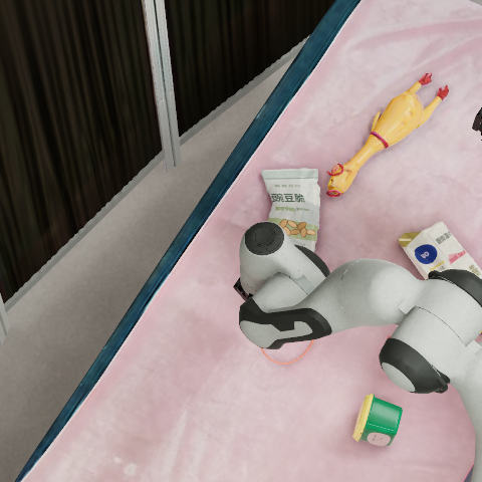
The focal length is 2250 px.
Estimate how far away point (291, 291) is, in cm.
386.4
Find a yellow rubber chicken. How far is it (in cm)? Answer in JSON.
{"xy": [402, 122], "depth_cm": 436.9}
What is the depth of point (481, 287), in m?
3.559
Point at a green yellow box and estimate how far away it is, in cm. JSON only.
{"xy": [379, 426], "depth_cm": 407.4}
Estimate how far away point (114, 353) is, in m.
4.261
